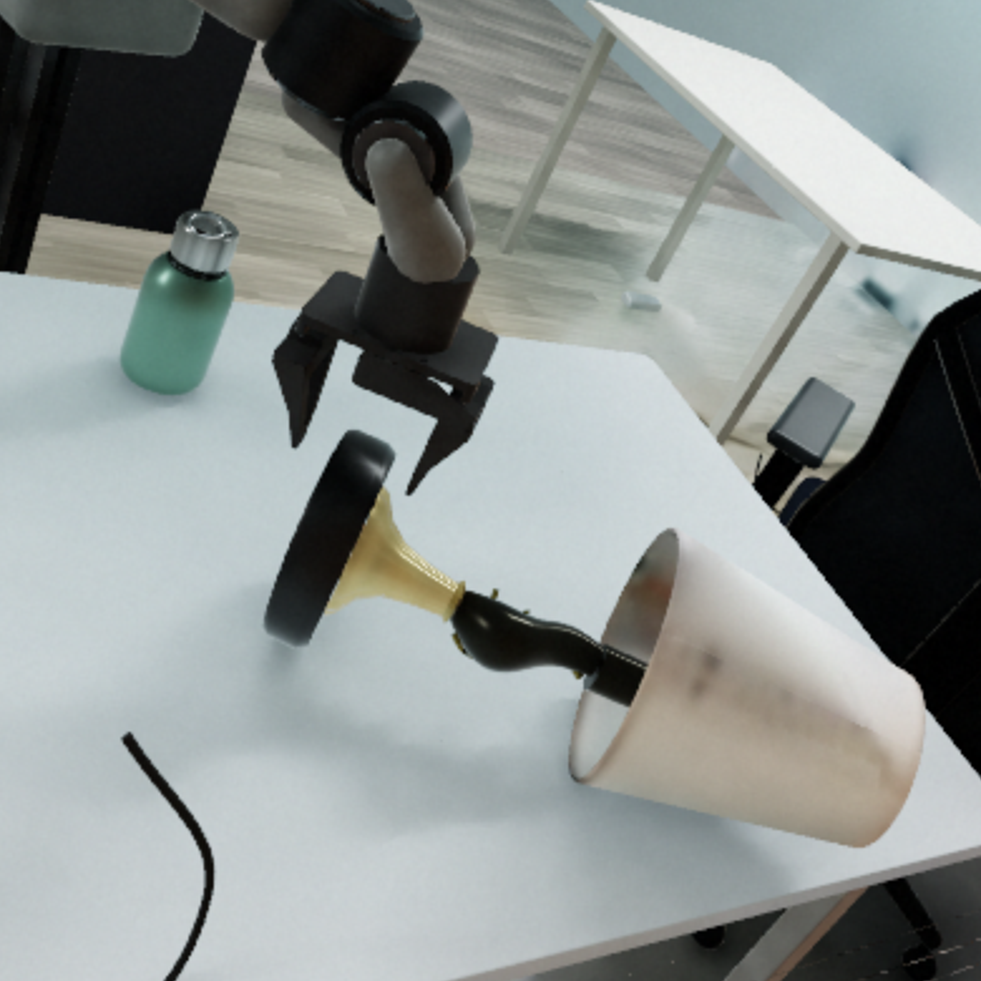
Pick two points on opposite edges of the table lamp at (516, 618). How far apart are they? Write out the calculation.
Actual span ≈ 38.3 cm
Edge pixels: (289, 543), (922, 754)
Span in the image = √((922 − 289)² + (754 − 543)²) = 667 px
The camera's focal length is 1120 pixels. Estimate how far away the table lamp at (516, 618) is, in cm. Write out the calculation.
Depth = focal length × actual span / span in the image = 1120 × 38.3 / 667 = 64.3 cm
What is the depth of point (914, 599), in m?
1.42
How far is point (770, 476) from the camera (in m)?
1.65
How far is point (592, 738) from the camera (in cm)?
73.7
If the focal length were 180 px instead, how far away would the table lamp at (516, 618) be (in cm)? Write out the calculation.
Depth = focal length × actual span / span in the image = 180 × 38.3 / 667 = 10.3 cm
